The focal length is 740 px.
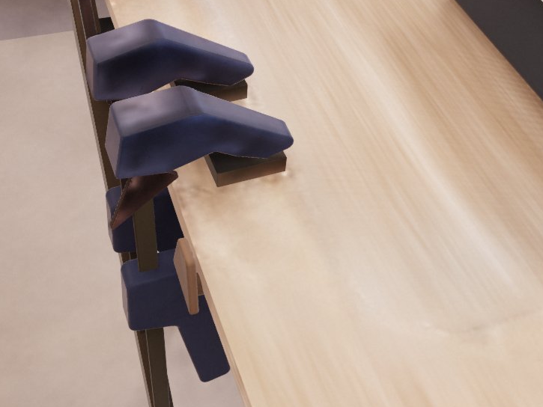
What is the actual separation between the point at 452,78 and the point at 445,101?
0.068ft

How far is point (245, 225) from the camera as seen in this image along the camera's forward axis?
0.315 metres

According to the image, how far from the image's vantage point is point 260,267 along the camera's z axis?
11.88 inches

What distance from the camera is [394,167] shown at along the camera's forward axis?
0.343 meters

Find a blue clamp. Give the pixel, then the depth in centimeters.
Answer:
[157,301], 37.7 centimeters

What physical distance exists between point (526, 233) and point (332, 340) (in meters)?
0.104

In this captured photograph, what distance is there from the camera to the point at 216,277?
29.8cm

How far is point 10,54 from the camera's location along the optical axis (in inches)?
57.51

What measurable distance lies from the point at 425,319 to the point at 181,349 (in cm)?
81.2

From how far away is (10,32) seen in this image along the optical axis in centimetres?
150.5

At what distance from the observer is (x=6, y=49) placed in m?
1.470

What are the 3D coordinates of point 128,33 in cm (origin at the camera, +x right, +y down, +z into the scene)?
(-6.2, -7.4, 32.5)

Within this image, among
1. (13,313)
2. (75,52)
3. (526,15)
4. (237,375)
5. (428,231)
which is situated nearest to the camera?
(237,375)

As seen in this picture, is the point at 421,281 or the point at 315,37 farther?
the point at 315,37

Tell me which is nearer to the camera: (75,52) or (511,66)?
(511,66)

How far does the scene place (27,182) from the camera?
1.250m

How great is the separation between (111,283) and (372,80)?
82.1 cm

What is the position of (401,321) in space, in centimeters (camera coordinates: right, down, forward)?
(5.0, 4.5, 28.9)
